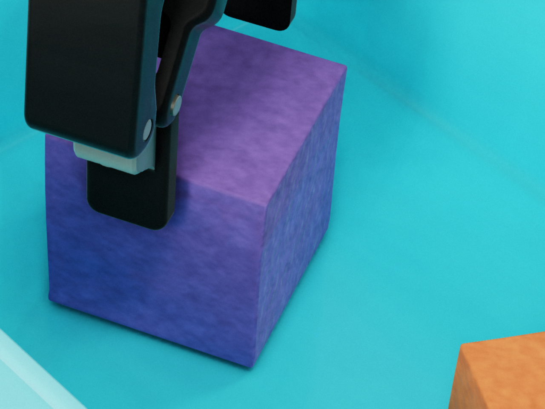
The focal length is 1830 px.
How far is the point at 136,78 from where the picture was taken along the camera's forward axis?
39.2 cm

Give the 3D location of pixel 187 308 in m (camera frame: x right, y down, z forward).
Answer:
(-0.023, 0.028, 0.490)

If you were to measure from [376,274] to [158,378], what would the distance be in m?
0.075

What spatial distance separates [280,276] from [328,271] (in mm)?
37

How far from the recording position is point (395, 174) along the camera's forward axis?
56.2 cm

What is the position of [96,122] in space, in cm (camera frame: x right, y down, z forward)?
(-3.9, -1.8, 40.2)

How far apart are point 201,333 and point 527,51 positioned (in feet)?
0.439

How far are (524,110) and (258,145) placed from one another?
0.116 m

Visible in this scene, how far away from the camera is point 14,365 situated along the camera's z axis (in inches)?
14.03

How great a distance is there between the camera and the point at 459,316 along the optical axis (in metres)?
0.520

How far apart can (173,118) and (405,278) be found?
0.126 m

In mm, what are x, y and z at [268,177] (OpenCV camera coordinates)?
(-1, -7, 462)

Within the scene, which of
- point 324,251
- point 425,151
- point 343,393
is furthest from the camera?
point 425,151

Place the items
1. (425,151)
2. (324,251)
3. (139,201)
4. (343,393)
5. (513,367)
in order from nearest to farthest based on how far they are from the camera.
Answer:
1. (513,367)
2. (139,201)
3. (343,393)
4. (324,251)
5. (425,151)

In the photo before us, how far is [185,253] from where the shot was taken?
0.477 metres

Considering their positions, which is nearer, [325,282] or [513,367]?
[513,367]

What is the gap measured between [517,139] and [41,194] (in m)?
0.146

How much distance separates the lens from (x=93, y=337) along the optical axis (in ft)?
1.654

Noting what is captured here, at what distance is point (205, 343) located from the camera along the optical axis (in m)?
0.496

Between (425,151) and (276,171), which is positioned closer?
(276,171)

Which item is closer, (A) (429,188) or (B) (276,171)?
(B) (276,171)

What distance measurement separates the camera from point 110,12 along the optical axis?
0.384m

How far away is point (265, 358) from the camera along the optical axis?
50.3 cm
